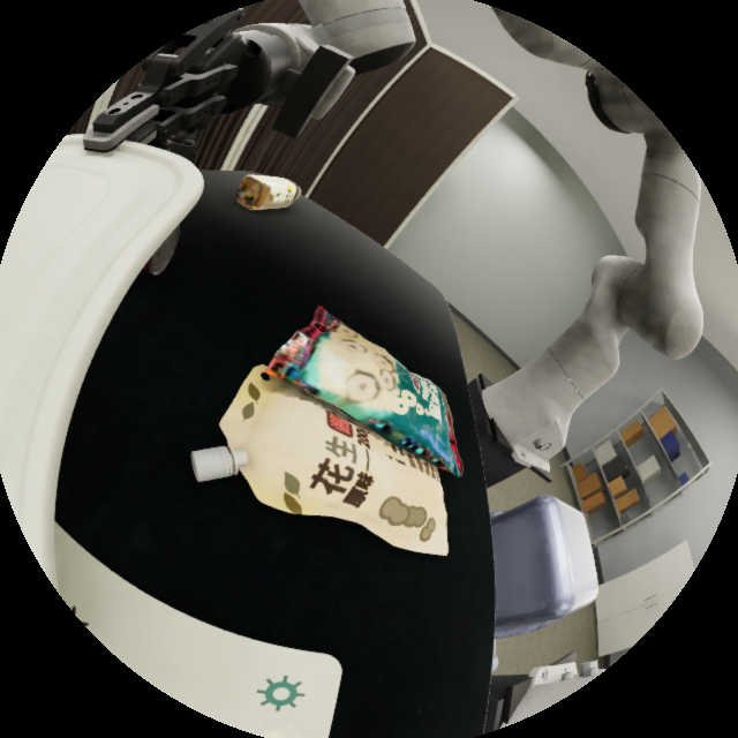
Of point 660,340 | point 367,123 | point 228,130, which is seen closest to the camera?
point 660,340

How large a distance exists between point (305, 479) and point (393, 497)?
0.201ft

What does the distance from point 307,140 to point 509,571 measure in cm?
146.8

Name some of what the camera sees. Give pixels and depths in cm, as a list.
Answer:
- snack bag (415,428): 20.1 cm
- cream pouch (364,489): 15.6 cm
- drink bottle (264,193): 36.1 cm

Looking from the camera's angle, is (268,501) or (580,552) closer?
(268,501)

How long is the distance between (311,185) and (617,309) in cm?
137.9

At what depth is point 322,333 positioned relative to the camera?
0.807 feet

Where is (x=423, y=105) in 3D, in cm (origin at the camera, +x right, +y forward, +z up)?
(26.0, 78.7, 125.1)

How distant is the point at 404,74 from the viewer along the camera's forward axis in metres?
0.69

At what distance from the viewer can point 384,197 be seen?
3.644ft

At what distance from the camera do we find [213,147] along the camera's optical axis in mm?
556

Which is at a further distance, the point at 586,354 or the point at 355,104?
the point at 355,104

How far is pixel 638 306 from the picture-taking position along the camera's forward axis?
222 mm

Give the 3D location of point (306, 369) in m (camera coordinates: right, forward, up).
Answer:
(-0.046, 0.191, 0.000)

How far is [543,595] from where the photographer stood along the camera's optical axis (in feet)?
0.66

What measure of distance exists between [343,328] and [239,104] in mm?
232

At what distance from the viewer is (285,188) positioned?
1.346 feet

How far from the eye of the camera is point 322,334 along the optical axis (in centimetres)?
24.4
